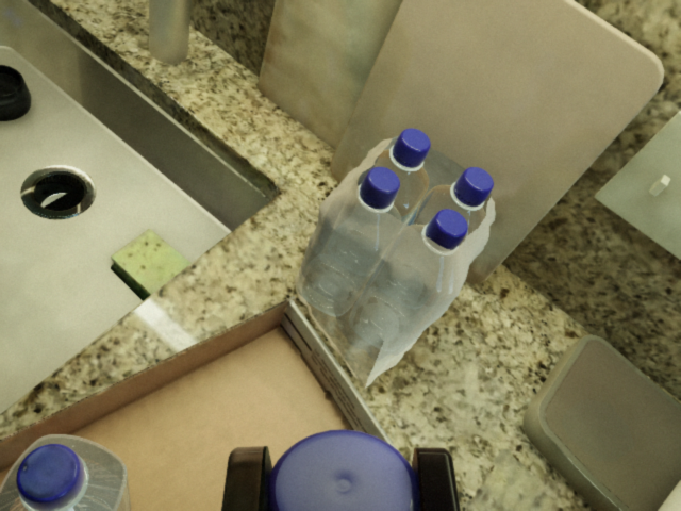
How far is the bottle at <457, 227> away from the point at <123, 290>? Report lengths in millimeters. Answer: 431 millimetres
How far do you reckon the point at <623, 467> is from the point at <667, 296>? Report lengths in millimeters. Answer: 176 millimetres
In terms of depth, which comes first from the camera: the point at <623, 467> or the bottle at <457, 227>? Answer: The bottle at <457, 227>
What's the z-distance of the point at <551, 50> from the camera? Report lengths in millimeters. Answer: 477 millimetres
What depth does the camera see the point at <77, 362> at? Report lengths in millimeters. Answer: 491 millimetres
How far off is the point at <272, 127> from whoever took this picture? Report lengths in millimeters. Answer: 709 millimetres
Length of the straight line joining the point at <551, 50> and the point at <77, 362>? Report lengths in millimeters. Answer: 482 millimetres
